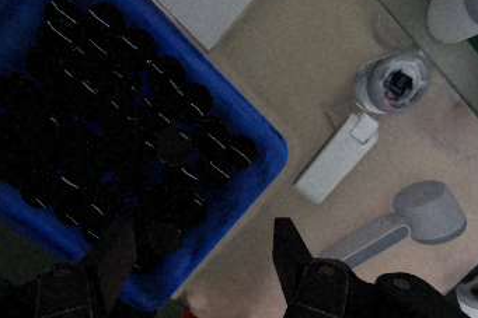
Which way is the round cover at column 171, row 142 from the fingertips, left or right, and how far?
left: 0.042m
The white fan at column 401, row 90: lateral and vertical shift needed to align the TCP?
right: 0.185m, up: 0.061m
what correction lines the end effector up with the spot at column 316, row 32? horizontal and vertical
right: 0.110m, up: 0.118m
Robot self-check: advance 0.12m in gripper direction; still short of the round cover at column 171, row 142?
yes
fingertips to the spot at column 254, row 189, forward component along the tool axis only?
0.154m
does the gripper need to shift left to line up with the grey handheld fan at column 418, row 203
no
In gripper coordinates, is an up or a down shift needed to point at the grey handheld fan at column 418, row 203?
down
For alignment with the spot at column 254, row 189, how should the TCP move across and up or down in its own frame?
right: 0.042m, down: 0.035m
